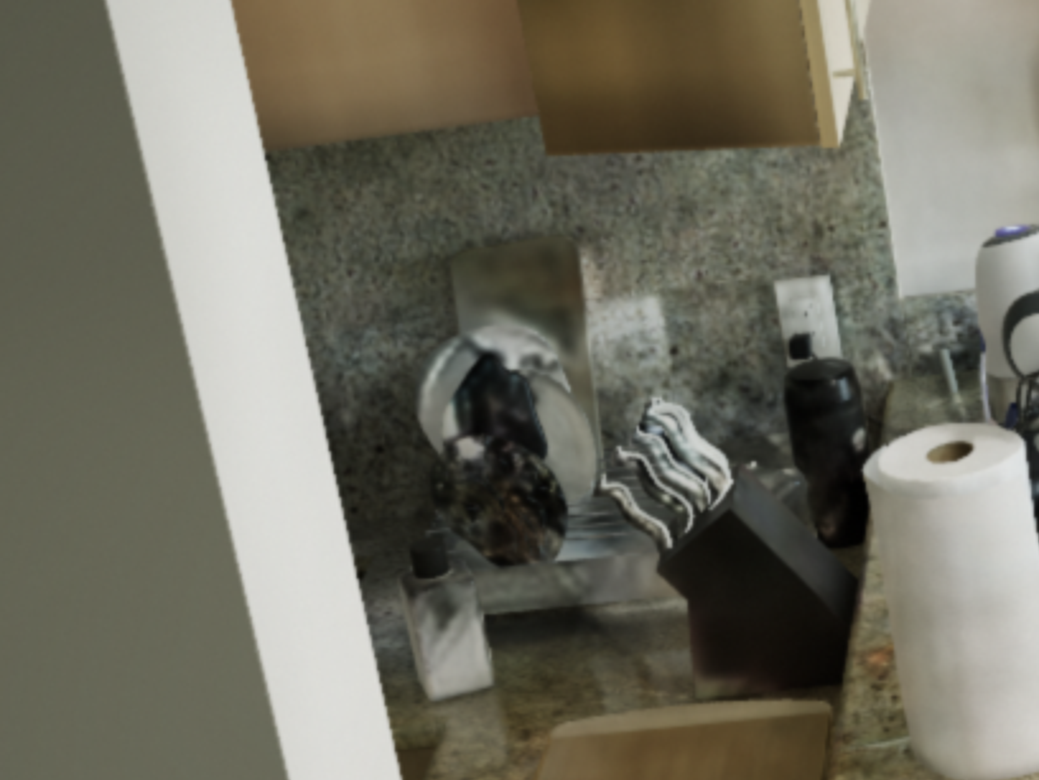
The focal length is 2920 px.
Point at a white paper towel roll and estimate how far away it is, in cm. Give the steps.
Pixel: (943, 607)
Opposite edges: (938, 426), (996, 779)
Apparent span = √((996 - 938)² + (779 - 426)²) = 358 px
Physical span ≈ 32.2 cm
Distance from the camera = focal length × physical span / apparent span = 2920 × 32.2 / 358 = 262.6 cm
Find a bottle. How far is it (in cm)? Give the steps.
Pixel: (459, 643)
Opposite edges: (436, 579), (460, 693)
Apparent span = √((460 - 436)² + (693 - 579)²) = 116 px
Physical span ≈ 13.5 cm
Distance from the camera = focal length × physical span / apparent span = 2920 × 13.5 / 116 = 339.8 cm
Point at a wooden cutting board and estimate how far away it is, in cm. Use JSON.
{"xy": [714, 776], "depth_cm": 288.3}
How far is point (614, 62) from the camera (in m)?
2.957
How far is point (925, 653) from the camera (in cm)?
258.8
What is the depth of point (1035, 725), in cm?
260.1
